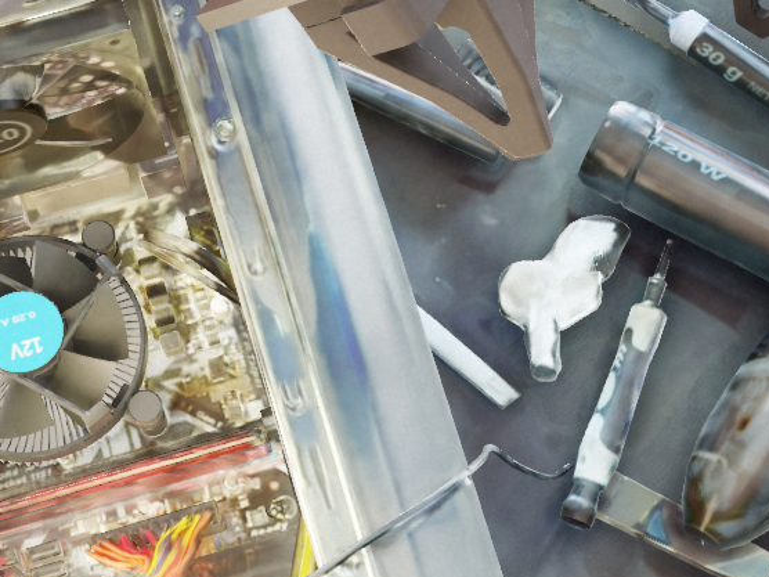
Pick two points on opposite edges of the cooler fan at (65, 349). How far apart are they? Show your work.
Physical size: about 9.1 cm
Edges: (42, 235), (86, 450)
Size in the image = sqrt((86 - 42)^2 + (450 - 235)^2) = 219 px
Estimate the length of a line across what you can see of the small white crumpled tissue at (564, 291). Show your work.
Physical size: about 4.0 cm
Edges: (515, 262), (594, 309)
Size in the image = sqrt((594 - 515)^2 + (309 - 262)^2) = 92 px
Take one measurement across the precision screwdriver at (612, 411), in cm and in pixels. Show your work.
Physical size: about 13.6 cm
Edges: (574, 527), (670, 239)
Size in the image = sqrt((670 - 574)^2 + (527 - 239)^2) = 304 px
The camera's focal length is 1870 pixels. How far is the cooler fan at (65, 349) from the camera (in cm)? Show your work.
Depth = focal length * physical size / size in the image = 1870 * 9.1 / 219 = 77.7 cm
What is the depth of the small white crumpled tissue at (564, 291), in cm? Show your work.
Depth = focal length * physical size / size in the image = 1870 * 4.0 / 92 = 81.3 cm
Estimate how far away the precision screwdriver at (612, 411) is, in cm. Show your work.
Depth = focal length * physical size / size in the image = 1870 * 13.6 / 304 = 83.7 cm
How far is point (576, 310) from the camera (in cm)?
80.0
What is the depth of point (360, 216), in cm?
63.4
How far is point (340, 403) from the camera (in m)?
0.608
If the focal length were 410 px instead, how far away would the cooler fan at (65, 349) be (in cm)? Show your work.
Depth = focal length * physical size / size in the image = 410 * 9.1 / 219 = 17.0 cm
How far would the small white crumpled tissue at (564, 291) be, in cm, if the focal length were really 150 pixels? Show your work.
Depth = focal length * physical size / size in the image = 150 * 4.0 / 92 = 6.5 cm
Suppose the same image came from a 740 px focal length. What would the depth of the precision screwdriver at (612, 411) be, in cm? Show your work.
Depth = focal length * physical size / size in the image = 740 * 13.6 / 304 = 33.1 cm
